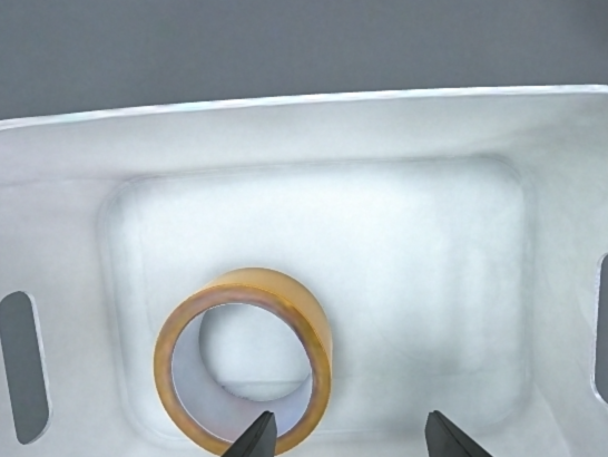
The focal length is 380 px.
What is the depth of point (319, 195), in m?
0.227
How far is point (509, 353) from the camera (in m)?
0.242
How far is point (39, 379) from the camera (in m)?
0.244
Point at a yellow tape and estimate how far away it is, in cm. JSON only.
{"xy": [213, 409], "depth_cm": 21.9}
